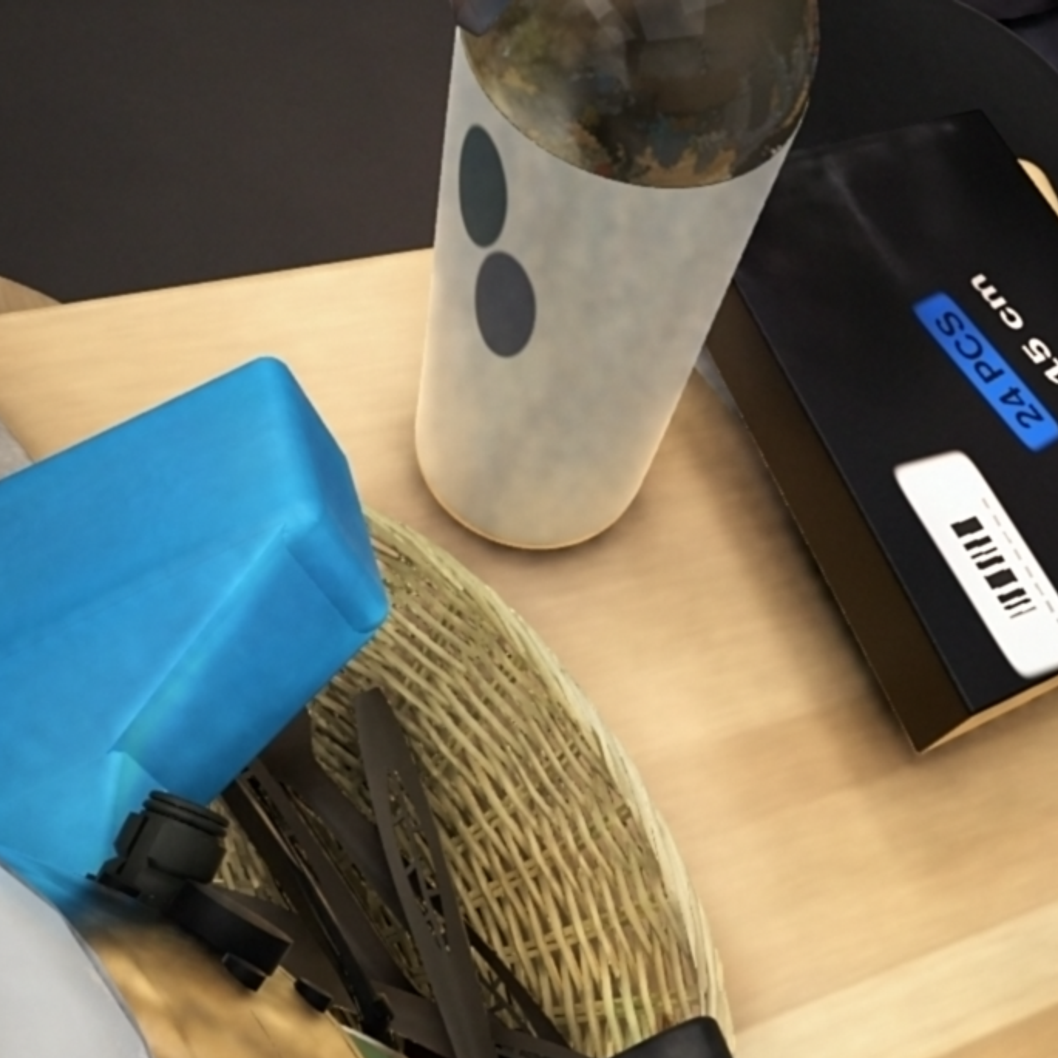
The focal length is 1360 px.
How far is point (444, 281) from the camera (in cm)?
31.5
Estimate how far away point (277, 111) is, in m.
1.581
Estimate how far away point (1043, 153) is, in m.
0.791
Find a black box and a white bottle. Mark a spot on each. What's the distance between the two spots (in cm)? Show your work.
Black box: at (1046, 419), depth ≈ 41.4 cm
White bottle: at (538, 444), depth ≈ 34.4 cm
Difference across the image ≈ 14.5 cm
Depth difference = 41.4 - 34.4 = 7.0 cm
Total distance = √(difference across the image² + depth difference²) = √(14.5² + 7.0²) = 16.1 cm
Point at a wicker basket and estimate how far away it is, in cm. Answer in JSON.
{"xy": [701, 952], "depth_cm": 31.9}
